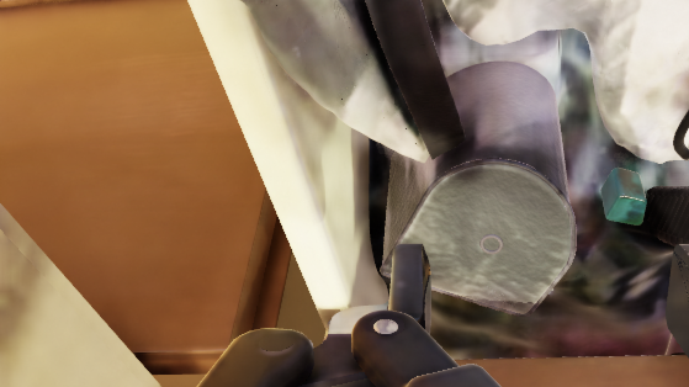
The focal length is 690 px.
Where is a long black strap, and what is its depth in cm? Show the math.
Pixel: (409, 25)
Opposite edges: (381, 44), (430, 29)
Apparent size = sqrt((430 - 381)**2 + (44 - 29)**2) = 51 px
Physical size ~ 1.2 cm
Depth = focal length * physical size / apparent size = 690 * 1.2 / 51 = 16.2 cm
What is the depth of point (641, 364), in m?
0.199
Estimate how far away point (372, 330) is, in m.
0.118
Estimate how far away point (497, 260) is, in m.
0.219
